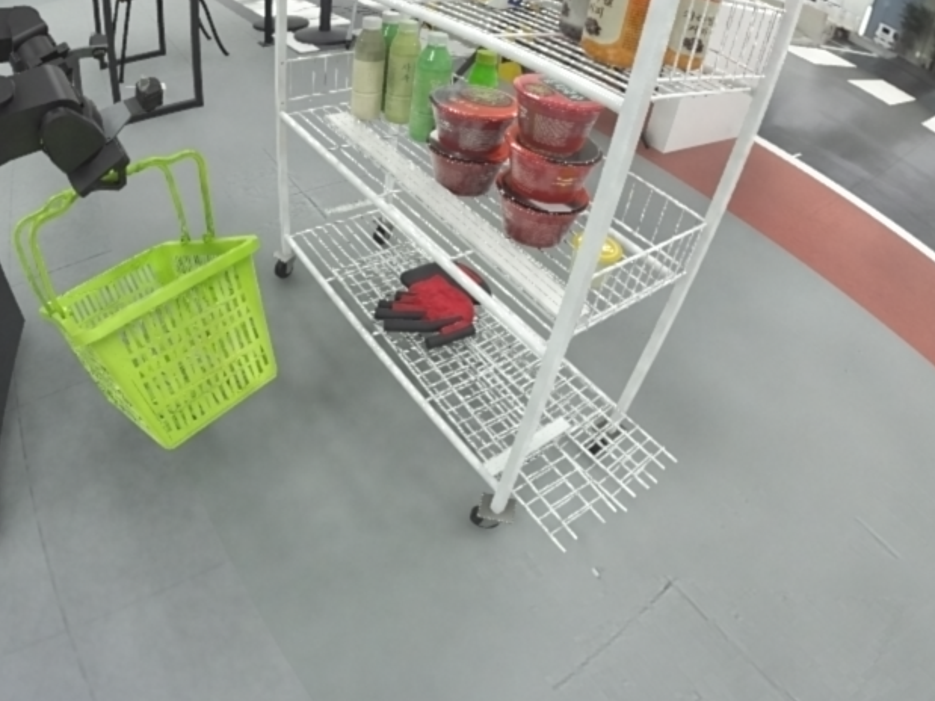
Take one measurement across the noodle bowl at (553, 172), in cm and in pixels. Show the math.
Actual size: about 9.5 cm
Edge pixels: (509, 159), (589, 174)
Size in the image = sqrt((589 - 509)^2 + (174 - 159)^2) = 81 px
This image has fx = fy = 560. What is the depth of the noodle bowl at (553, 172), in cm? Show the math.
Distance = focal length * actual size / size in the image = 560 * 9.5 / 81 = 65.7 cm
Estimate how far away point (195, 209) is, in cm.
130.8
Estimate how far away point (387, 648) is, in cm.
63.7
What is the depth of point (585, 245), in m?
0.47
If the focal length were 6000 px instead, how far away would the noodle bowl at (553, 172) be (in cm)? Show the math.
Distance = focal length * actual size / size in the image = 6000 * 9.5 / 81 = 703.7 cm
